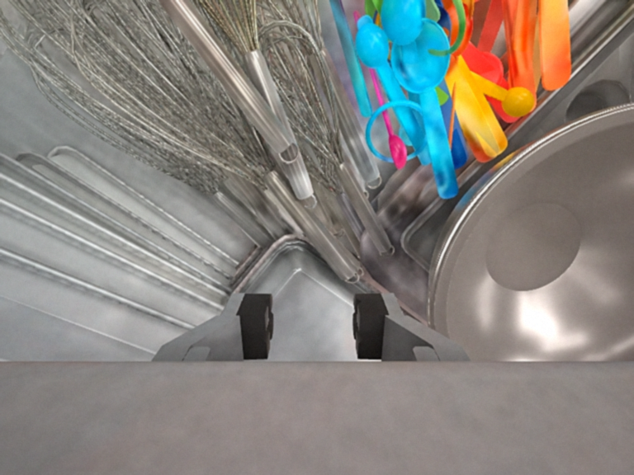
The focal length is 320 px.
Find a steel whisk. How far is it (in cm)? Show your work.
Location: (222, 63)
Edge pixels: (221, 84), (241, 69)
Span in the image = √((241 − 221)² + (84 − 69)²) = 25 px
Actual span ≈ 1.5 cm
Distance from the camera = focal length × actual span / span in the image = 320 × 1.5 / 25 = 19.2 cm
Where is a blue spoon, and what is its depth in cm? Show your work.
Location: (408, 23)
Edge pixels: (384, 32), (420, 32)
Span in the image = 420 − 384 = 36 px
Actual span ≈ 2.4 cm
Distance from the camera = focal length × actual span / span in the image = 320 × 2.4 / 36 = 21.3 cm
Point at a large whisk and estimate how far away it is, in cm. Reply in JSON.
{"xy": [272, 180], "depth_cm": 23.8}
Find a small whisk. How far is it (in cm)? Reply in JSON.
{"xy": [339, 166], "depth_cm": 26.3}
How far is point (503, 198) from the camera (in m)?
0.280
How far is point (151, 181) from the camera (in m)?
0.333
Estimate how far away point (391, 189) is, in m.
0.329
